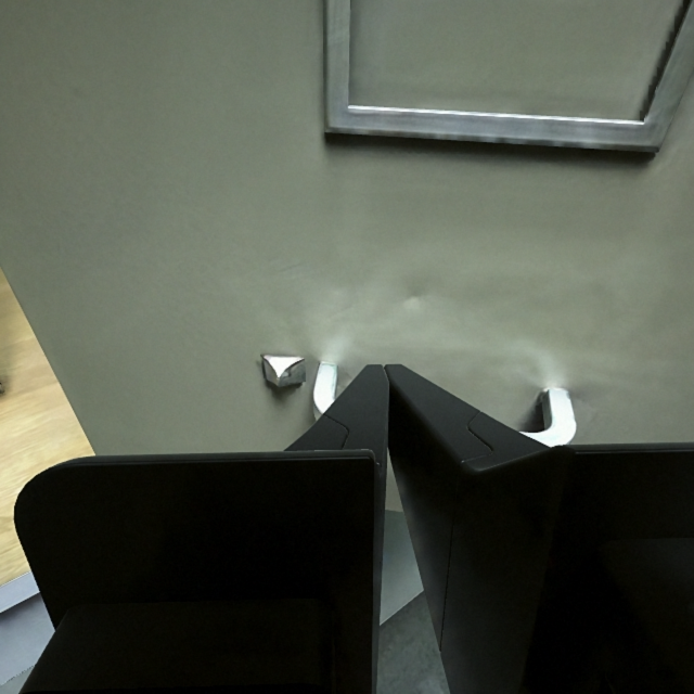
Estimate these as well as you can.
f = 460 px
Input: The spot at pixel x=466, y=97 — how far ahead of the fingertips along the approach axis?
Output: About 1.4 inches
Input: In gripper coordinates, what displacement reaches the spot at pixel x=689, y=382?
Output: 4.4 inches to the right, 0.9 inches down and 1.7 inches forward
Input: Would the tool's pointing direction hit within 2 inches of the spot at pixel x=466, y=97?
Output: No
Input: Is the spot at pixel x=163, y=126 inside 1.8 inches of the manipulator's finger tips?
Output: No
